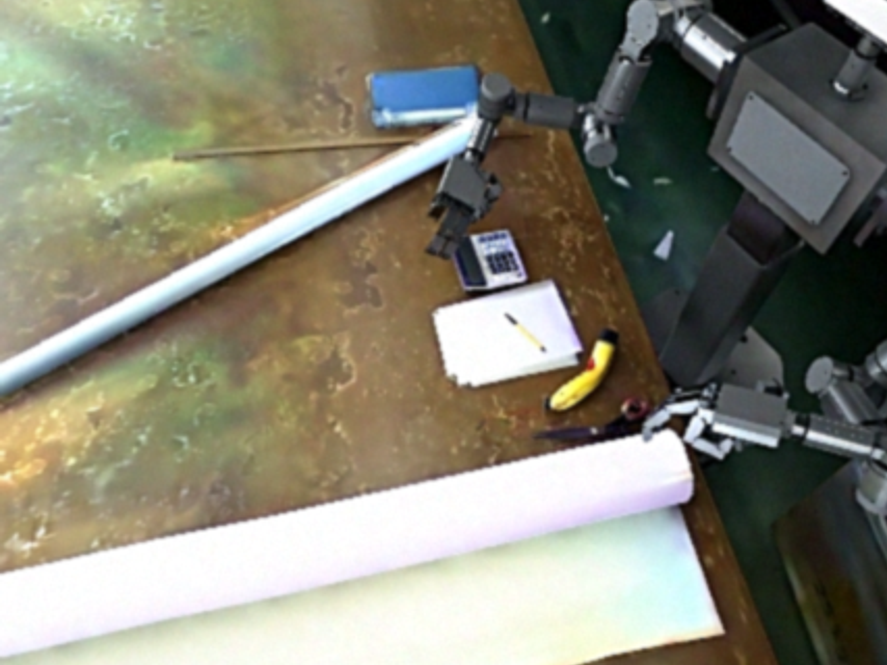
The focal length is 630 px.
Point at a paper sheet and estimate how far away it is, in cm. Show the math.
Position in the image: (485, 346)
Opposite edges: (449, 347), (566, 314)
Apparent size = sqrt((566 - 449)^2 + (347 - 314)^2) = 122 px
Physical size: about 28.6 cm
Distance = focal length * physical size / apparent size = 630 * 28.6 / 122 = 147.7 cm
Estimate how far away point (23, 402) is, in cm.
132.5
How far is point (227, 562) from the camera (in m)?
1.06
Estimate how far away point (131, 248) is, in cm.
152.7
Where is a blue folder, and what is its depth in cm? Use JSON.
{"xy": [391, 92], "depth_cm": 181.3}
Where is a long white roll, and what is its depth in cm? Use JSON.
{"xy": [414, 156], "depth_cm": 162.7}
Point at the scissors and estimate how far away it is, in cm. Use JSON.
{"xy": [638, 420], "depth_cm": 135.1}
